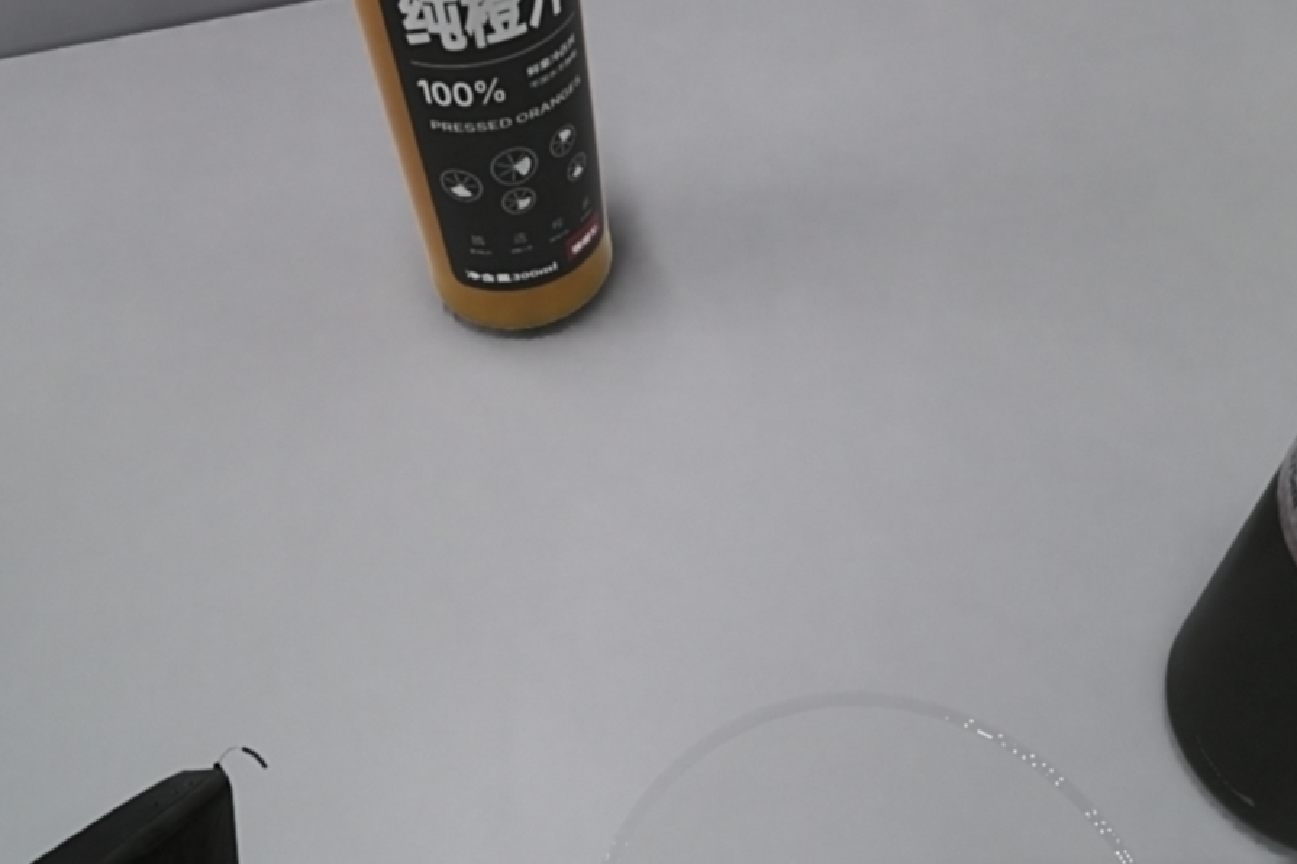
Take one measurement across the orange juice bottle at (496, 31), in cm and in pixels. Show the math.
True size ≈ 5.1 cm
Edges: (366, 47), (583, 21)
Size in the image = √((583 − 366)² + (47 − 21)²) = 219 px
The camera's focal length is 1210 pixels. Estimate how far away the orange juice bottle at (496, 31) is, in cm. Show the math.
Distance from the camera = focal length × true size / size in the image = 1210 × 5.1 / 219 = 28.2 cm
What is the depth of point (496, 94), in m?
0.28
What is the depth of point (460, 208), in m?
0.30
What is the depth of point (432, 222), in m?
0.32
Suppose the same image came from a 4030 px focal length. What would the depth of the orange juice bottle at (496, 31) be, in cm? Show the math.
Distance from the camera = focal length × true size / size in the image = 4030 × 5.1 / 219 = 93.8 cm
